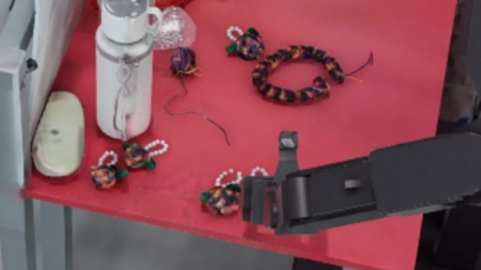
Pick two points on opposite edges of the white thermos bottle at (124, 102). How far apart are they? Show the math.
Physical size ≈ 14.5 cm
Edge pixels: (124, 42), (124, 141)
Size in pixels = 141 - 42 = 99 px
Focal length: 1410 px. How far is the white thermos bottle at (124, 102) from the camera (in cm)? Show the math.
Depth = focal length · physical size / size in pixels = 1410 · 14.5 / 99 = 206.5 cm
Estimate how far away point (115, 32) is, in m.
2.04
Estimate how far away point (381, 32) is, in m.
2.46
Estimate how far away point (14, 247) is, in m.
2.24
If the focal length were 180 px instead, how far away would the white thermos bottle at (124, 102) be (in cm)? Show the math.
Depth = focal length · physical size / size in pixels = 180 · 14.5 / 99 = 26.4 cm
